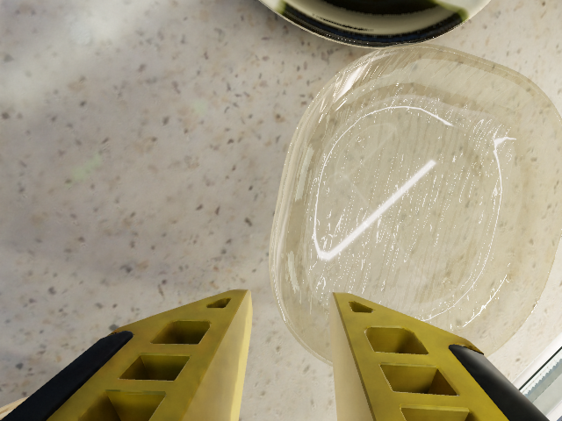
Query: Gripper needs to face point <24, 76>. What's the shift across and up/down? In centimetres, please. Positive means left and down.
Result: (+9.7, -6.2)
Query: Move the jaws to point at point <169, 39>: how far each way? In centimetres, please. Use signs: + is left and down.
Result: (+4.9, -7.4)
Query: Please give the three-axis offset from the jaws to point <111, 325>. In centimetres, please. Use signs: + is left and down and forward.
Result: (+7.5, +3.3, +1.5)
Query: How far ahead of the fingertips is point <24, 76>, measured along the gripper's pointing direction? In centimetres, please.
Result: 4.3
